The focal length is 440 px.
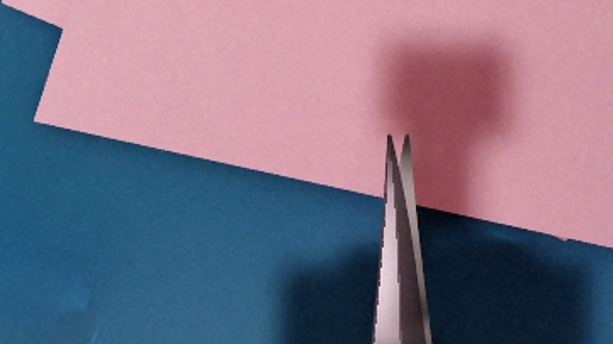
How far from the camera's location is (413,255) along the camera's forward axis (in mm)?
79

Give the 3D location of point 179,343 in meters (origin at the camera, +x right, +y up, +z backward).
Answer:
(-0.039, -0.058, -0.153)

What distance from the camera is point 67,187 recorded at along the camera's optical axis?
0.173 metres

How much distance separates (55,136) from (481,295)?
6.15 inches

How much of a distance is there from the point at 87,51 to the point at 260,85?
0.059 metres

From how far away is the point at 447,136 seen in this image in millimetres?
145

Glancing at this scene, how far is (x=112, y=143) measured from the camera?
6.84 inches

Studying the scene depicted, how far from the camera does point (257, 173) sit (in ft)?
0.529

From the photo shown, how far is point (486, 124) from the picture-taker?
143 mm

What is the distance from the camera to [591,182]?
131 millimetres

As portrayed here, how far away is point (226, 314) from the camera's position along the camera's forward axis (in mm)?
152

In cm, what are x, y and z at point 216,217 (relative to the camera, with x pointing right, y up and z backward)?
(-2.8, -1.7, -16.0)

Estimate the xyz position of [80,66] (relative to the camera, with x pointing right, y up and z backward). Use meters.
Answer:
(-0.071, 0.033, -0.175)

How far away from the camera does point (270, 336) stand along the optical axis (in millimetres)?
148
